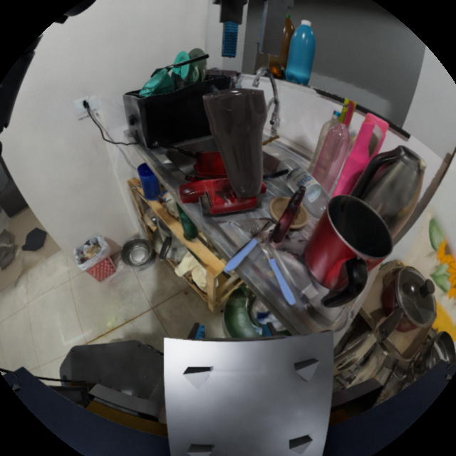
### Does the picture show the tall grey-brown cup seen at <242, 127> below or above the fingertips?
In the picture, the tall grey-brown cup seen at <242, 127> is above the fingertips.

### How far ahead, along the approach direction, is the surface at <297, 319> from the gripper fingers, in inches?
6.4 inches more.

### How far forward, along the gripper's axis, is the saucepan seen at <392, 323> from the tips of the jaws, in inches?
Estimated 4.1 inches.

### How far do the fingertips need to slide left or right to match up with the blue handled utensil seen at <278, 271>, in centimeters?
For the blue handled utensil seen at <278, 271>: 9.2 centimeters right.

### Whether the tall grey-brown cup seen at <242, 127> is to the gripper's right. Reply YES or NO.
YES

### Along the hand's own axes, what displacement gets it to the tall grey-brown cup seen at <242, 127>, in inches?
Using the gripper's own axes, the move from the fingertips to the tall grey-brown cup seen at <242, 127> is 0.8 inches right, 9.9 inches up and 5.8 inches forward.

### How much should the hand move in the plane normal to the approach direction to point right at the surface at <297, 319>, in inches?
Aligning the claw with the surface at <297, 319> in the gripper's own frame takes 4.5 inches right and 2.9 inches down.

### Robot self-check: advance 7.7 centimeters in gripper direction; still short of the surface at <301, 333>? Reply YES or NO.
YES

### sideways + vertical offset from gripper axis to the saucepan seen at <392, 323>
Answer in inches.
The sideways and vertical offset from the gripper's axis to the saucepan seen at <392, 323> is 12.2 inches right and 4.0 inches down.

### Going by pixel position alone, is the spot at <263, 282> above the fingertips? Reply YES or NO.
YES.

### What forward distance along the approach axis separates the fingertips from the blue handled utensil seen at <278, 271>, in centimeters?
The blue handled utensil seen at <278, 271>: 21.6 centimeters.

